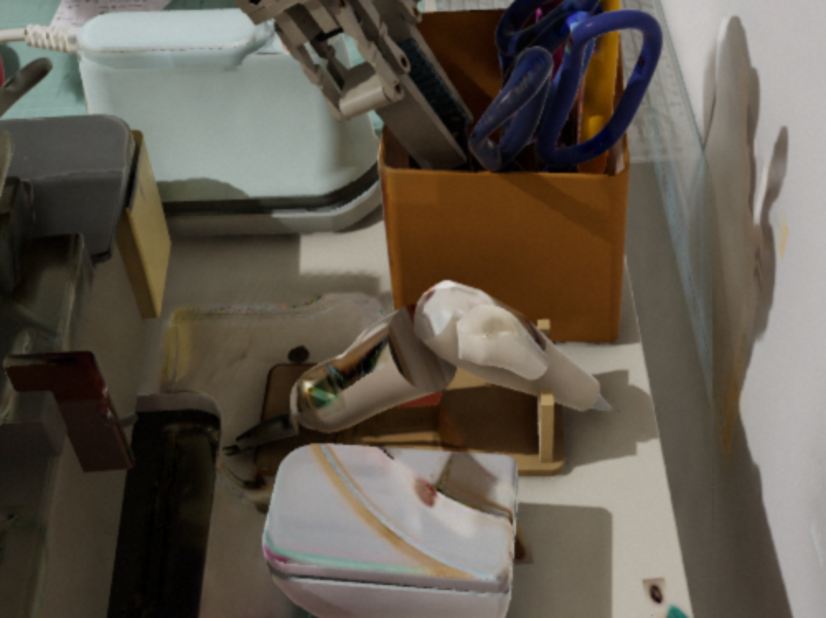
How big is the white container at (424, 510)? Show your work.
Real size ≈ 10.2 cm
Edges: (269, 509), (514, 524)
Size in the image = √((514 - 269)² + (524 - 509)²) = 245 px
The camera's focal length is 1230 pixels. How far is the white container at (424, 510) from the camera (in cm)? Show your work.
Depth = focal length × real size / size in the image = 1230 × 10.2 / 245 = 51.2 cm
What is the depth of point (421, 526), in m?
0.50
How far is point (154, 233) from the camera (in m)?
0.65
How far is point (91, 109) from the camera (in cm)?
68.1
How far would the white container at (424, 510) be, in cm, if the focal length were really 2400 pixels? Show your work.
Depth = focal length × real size / size in the image = 2400 × 10.2 / 245 = 99.9 cm
